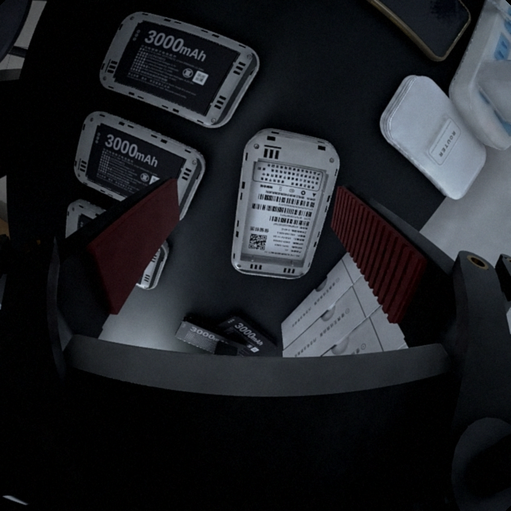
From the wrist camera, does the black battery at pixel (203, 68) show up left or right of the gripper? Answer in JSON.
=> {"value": "left"}
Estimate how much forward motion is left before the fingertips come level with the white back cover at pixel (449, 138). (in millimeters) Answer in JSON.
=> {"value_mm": 45}
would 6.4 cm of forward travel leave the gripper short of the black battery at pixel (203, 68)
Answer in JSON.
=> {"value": false}
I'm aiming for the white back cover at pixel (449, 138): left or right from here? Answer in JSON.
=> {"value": "right"}
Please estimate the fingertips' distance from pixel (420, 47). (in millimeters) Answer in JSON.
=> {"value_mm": 178}
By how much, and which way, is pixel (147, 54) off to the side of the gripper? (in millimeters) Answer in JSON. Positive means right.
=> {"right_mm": -72}
